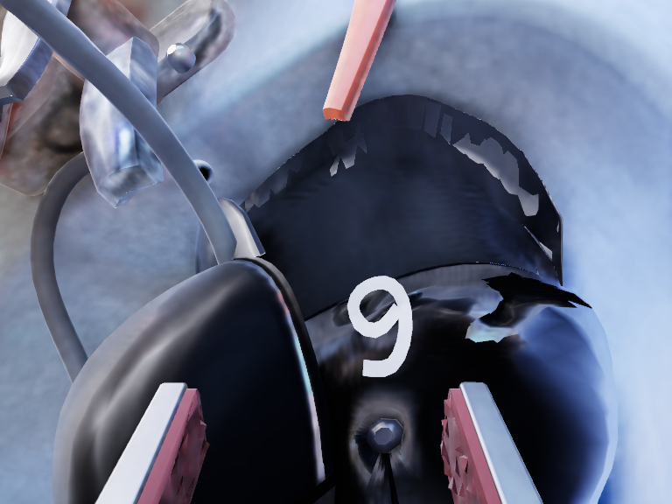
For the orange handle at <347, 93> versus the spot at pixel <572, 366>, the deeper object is the orange handle at <347, 93>.
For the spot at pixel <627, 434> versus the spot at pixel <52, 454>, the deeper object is the spot at pixel <52, 454>.
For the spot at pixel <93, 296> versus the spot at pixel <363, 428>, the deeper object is the spot at pixel <93, 296>.
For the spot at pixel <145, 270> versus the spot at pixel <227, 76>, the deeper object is the spot at pixel <145, 270>.
